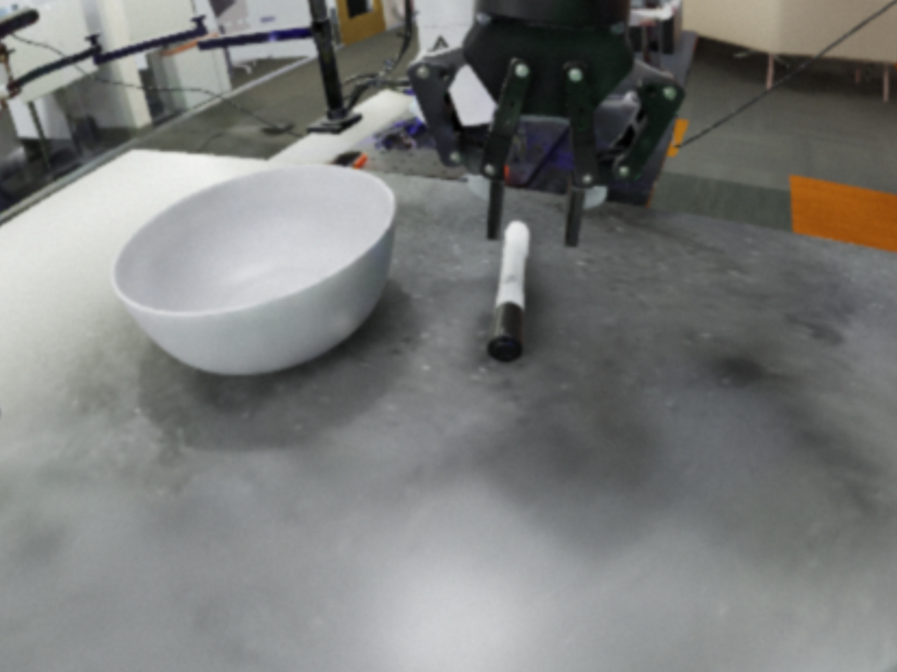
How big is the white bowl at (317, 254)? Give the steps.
Physical size ≈ 14.4 cm
Edge pixels: (132, 315), (396, 227)
Size in pixels = √((396 - 132)² + (315 - 227)²) = 278 px
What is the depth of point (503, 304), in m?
0.331
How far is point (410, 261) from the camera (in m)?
0.414
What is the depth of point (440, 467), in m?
0.261
